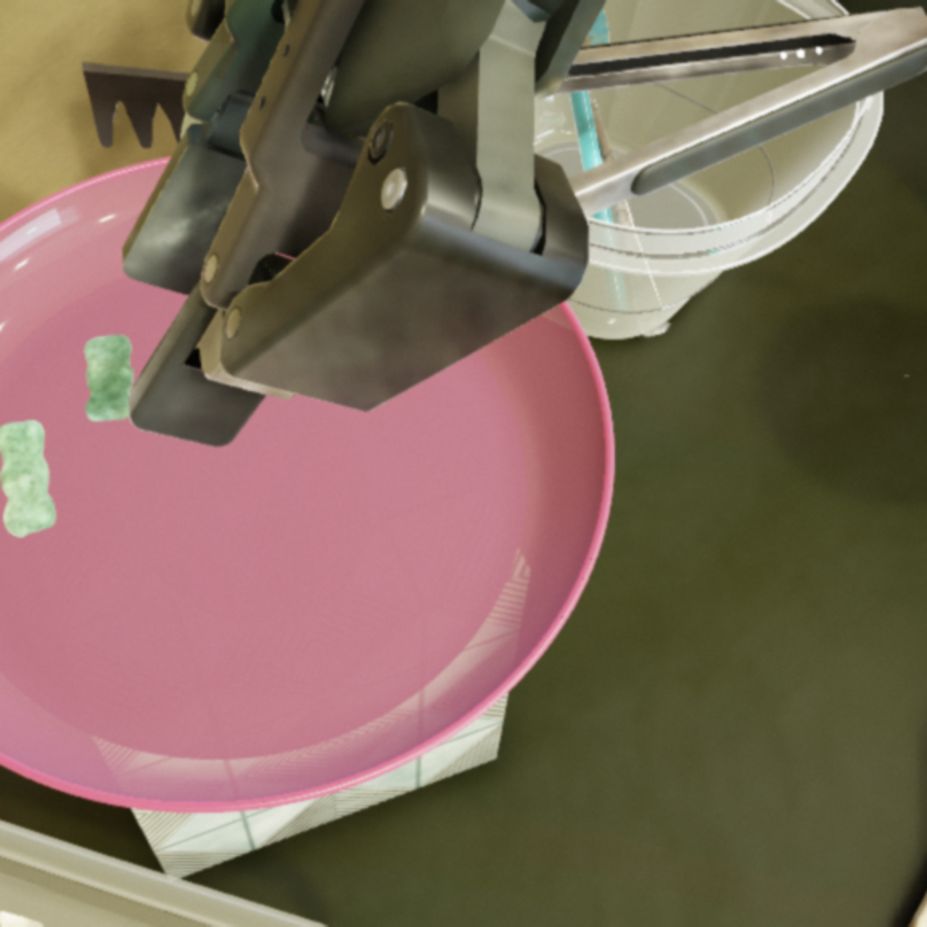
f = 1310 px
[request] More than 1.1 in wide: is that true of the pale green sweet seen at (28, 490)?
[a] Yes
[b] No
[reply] b
